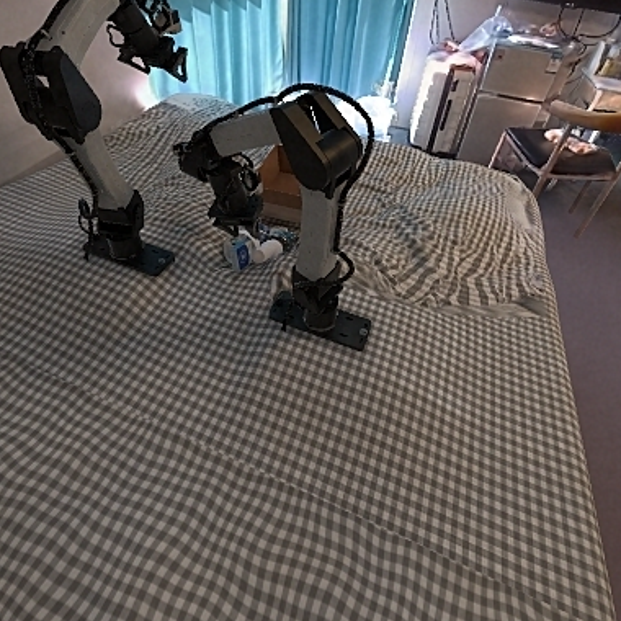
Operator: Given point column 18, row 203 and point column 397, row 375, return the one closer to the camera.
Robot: point column 397, row 375
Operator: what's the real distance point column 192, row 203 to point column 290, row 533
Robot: 72.8 centimetres
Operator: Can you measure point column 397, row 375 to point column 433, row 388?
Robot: 7.1 centimetres
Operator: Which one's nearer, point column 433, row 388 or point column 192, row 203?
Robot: point column 433, row 388
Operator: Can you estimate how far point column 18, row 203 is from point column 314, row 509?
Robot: 105.4 centimetres
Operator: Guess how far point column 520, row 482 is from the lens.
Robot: 71.8 centimetres
